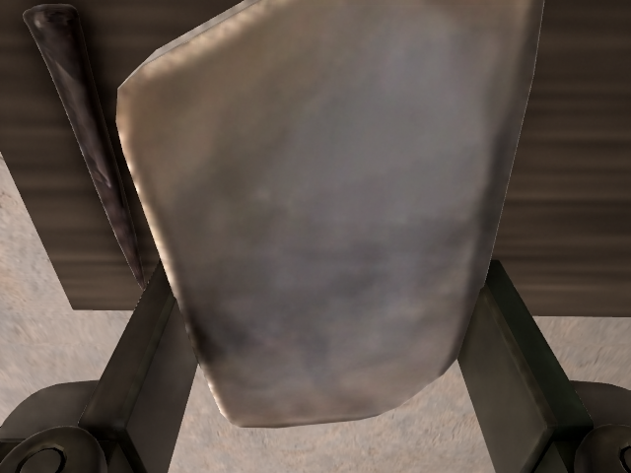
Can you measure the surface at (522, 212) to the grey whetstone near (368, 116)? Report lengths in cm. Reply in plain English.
The grey whetstone near (368, 116) lies at a distance from the surface at (522, 212) of about 11.7 centimeters.
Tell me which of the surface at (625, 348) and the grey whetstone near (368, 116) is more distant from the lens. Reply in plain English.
Between the surface at (625, 348) and the grey whetstone near (368, 116), the greater distance from the camera belongs to the surface at (625, 348).
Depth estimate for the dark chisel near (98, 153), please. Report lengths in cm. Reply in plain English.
From where the picture was taken, the dark chisel near (98, 153) is about 13.4 centimeters away.
